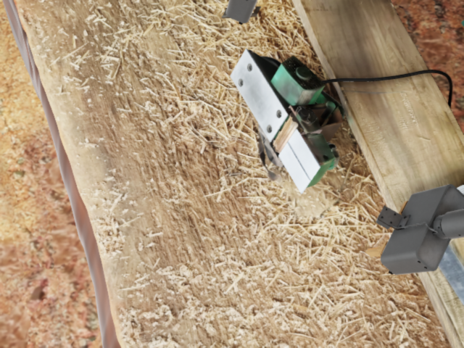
- How long is the electric hand planer at <299, 151> from one end to the other (m)?
- 0.29 m.
- From where this photo was taken, how far away is the black power cord (m)?
- 2.43 m.
- How far from the camera would you say the electric hand planer at <299, 151> is (m)?
- 2.32 m.
